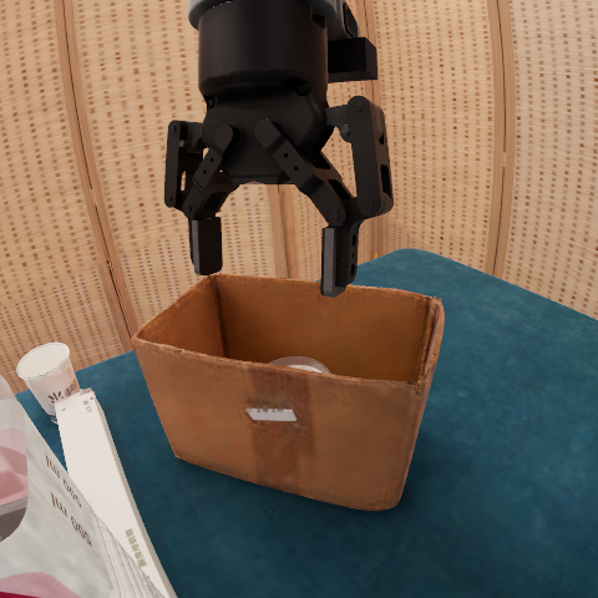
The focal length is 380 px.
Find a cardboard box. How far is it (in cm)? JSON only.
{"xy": [293, 431], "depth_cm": 27.3}
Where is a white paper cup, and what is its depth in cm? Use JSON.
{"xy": [42, 380], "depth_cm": 37.7}
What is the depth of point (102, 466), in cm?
30.7
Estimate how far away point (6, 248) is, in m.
0.887
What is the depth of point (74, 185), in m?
0.892
